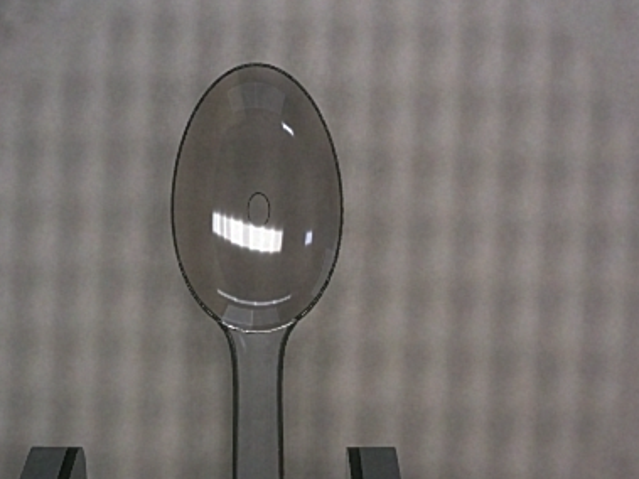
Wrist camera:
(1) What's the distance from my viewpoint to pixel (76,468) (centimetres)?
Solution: 16.4 cm
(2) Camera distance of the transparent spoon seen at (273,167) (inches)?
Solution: 8.5 in
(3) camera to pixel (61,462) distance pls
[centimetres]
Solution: 16.2 cm
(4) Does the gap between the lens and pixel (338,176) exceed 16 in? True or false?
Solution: False
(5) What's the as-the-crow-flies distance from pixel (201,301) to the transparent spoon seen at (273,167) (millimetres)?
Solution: 27 mm
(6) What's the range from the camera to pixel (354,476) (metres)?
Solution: 0.160 m
